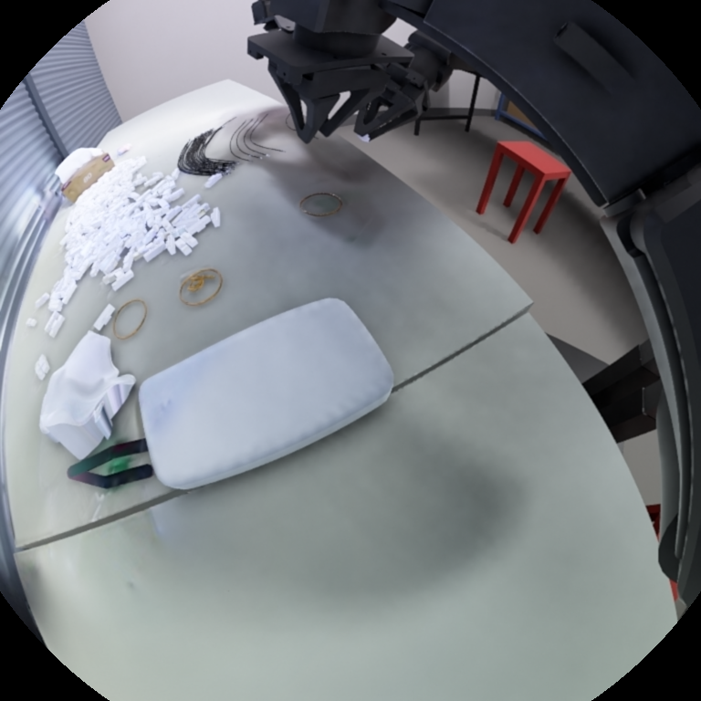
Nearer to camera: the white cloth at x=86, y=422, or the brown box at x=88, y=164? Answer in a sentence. The white cloth is in front.
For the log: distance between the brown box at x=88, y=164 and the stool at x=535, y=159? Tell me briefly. About 63.5 in, straight-line.
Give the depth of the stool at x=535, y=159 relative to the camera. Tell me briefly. 37.7 in or so.
